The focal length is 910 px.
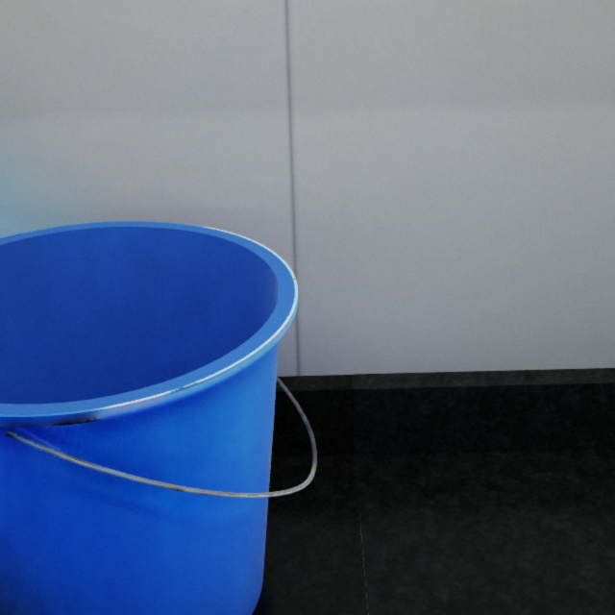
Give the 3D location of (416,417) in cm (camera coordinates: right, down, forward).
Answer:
(10.2, 10.3, 85.1)

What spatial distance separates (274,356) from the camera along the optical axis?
0.601 metres

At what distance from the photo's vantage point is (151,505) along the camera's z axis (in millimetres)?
547

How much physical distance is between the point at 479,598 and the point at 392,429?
0.196m

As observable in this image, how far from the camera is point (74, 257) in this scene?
28.51 inches

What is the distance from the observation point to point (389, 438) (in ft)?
2.829

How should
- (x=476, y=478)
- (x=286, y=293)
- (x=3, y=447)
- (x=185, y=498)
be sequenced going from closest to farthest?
(x=3, y=447) → (x=185, y=498) → (x=286, y=293) → (x=476, y=478)

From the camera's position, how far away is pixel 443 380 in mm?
847

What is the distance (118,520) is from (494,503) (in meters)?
0.384

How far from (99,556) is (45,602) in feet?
0.188

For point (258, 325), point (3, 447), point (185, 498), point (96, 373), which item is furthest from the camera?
point (96, 373)

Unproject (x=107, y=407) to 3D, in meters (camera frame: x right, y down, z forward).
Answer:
(-0.107, 0.054, 0.487)

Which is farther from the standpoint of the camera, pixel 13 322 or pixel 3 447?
pixel 13 322

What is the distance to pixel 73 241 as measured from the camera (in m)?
0.720

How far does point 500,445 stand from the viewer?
86.7cm

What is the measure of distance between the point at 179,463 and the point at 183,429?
0.97 inches

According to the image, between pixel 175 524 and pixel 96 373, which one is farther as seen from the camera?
pixel 96 373

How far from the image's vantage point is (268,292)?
654 mm

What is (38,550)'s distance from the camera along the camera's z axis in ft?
1.810

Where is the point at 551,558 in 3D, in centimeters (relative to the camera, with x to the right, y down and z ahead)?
(19.8, 20.4, 74.0)

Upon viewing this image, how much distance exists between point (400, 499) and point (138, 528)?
1.054ft

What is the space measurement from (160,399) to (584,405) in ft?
1.598

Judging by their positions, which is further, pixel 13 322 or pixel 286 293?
pixel 13 322
